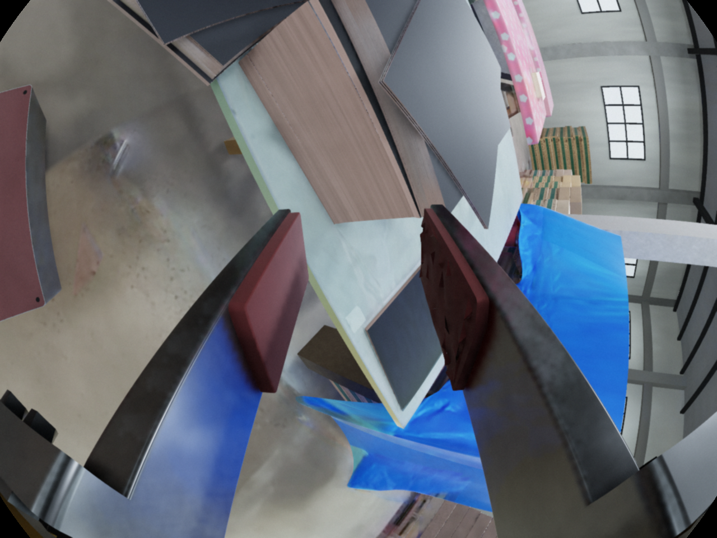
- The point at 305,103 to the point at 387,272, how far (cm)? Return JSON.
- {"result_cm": 30.4}
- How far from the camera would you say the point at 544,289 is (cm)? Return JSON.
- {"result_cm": 122.8}
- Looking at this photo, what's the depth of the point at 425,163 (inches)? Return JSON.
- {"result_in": 10.3}
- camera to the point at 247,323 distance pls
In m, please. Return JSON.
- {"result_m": 0.041}
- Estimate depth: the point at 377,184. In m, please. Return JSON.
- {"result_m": 0.308}
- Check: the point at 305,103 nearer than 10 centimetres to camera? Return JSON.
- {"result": false}
